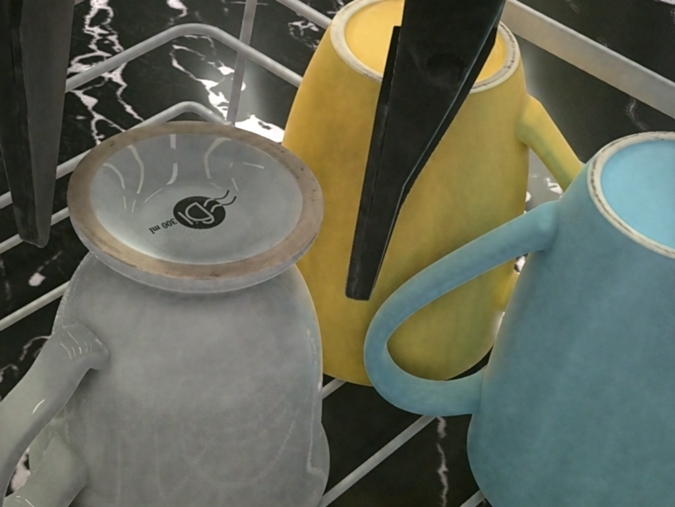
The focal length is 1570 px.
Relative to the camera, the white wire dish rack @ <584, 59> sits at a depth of 0.485 metres.
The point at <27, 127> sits 0.377 metres from the camera.
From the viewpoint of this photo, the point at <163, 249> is 0.396 metres away.
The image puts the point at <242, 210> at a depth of 0.411 metres.
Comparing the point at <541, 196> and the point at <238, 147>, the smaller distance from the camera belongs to the point at <238, 147>.
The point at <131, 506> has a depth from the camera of 0.418 metres.
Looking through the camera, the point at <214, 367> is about 0.397 metres away.
